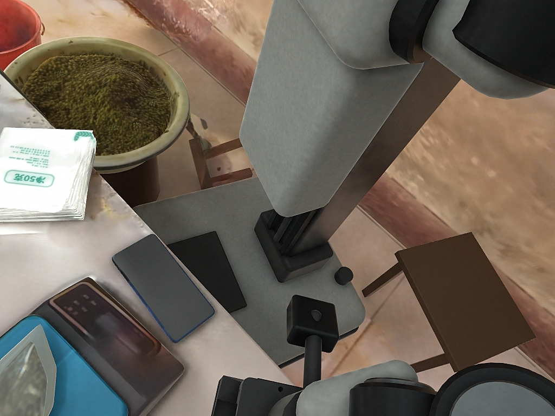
Is the dark phone seen at 155,262 nearer the camera than the wooden stool seen at 433,269 is? Answer yes or no. Yes.
Checking: how far is the dark phone seen at 155,262 from the wooden stool seen at 433,269? [millimetres] 698 millimetres.
I'd like the distance from the camera to the white bag seen at 34,165. [millimetres] 608 millimetres.
Which is nearer to us in this shot, the surface at 265,70 or the basin seen at 166,79? The surface at 265,70.
Work out how far the surface at 234,389 is from the camera's viewpoint. [millimetres] 319 millimetres.
